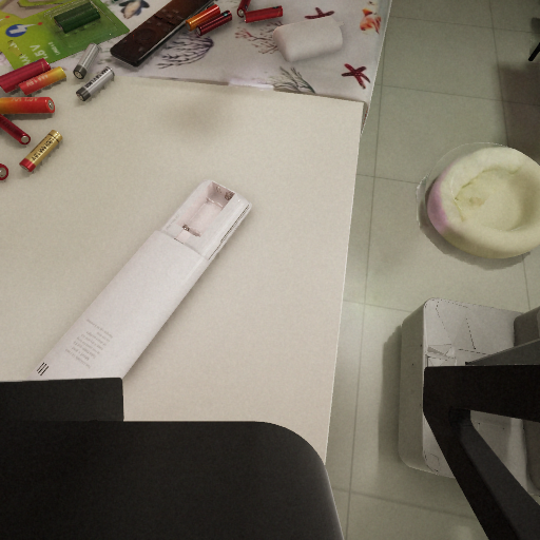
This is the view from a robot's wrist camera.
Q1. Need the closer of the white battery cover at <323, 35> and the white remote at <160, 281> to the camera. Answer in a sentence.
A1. I'd say the white remote.

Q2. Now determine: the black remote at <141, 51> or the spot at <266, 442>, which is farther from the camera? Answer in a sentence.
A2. The black remote at <141, 51> is further away.

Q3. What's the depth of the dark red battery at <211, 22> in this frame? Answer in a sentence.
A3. That's 37 centimetres.

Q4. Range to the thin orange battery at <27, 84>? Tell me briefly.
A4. Roughly 33 centimetres from the viewpoint.

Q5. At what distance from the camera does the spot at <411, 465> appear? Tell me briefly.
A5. Estimated at 103 centimetres.

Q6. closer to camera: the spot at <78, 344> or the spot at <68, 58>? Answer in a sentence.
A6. The spot at <78, 344> is closest.

